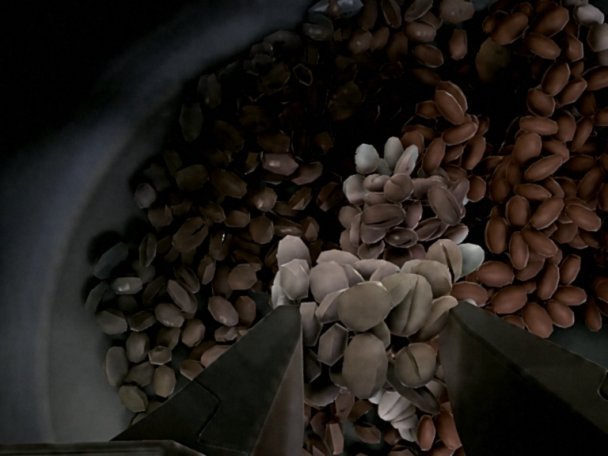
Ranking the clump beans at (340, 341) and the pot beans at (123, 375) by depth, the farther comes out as the pot beans.
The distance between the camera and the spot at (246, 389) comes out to 7.3 cm.
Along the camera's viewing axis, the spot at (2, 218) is 17.1 cm out.
